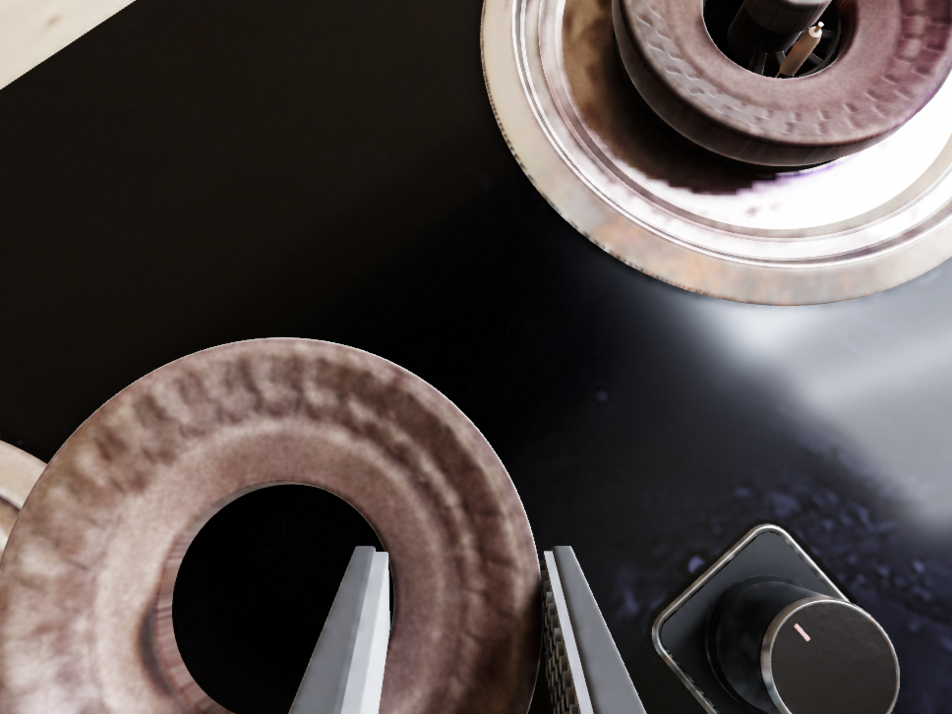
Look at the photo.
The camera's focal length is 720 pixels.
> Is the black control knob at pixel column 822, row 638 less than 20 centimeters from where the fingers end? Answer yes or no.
Yes.
